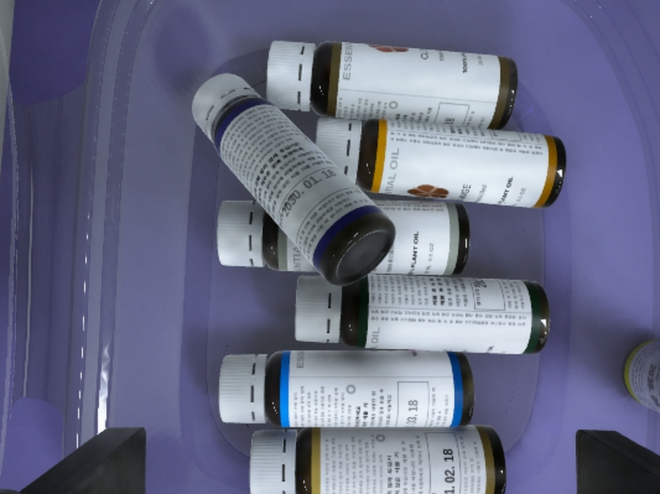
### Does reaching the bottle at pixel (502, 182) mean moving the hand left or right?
Right, no doubt.

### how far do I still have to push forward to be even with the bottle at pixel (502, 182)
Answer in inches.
Around 1.9 in forward.

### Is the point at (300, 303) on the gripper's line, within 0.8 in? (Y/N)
N.

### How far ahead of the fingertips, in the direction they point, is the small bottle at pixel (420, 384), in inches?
The small bottle at pixel (420, 384): 1.8 in.

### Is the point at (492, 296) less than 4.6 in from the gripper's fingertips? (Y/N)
Y.

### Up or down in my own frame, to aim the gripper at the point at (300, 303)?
Shift up.

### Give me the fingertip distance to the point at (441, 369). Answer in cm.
Looks like 5.8 cm.

